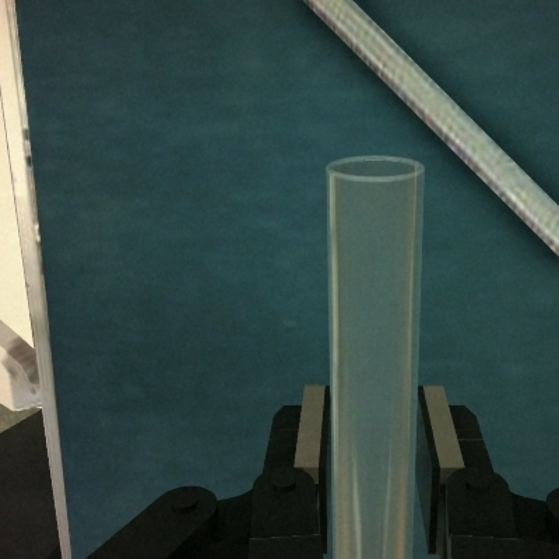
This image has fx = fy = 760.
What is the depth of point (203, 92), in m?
0.339
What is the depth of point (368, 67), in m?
0.321
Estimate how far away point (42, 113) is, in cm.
35.8
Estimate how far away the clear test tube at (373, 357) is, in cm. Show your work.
Physical size: about 2.0 cm
Endpoints: (330, 357), (419, 357)
Size in the image = 419 - 330 = 89 px
Distance from the camera = focal length * physical size / size in the image = 760 * 2.0 / 89 = 17.1 cm
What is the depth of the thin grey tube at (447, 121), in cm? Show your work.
Physical size: about 1.4 cm
Endpoints: (436, 133), (460, 109)
Size in the image = sqrt((460 - 436)^2 + (133 - 109)^2) = 34 px
Distance from the camera = focal length * physical size / size in the image = 760 * 1.4 / 34 = 31.3 cm
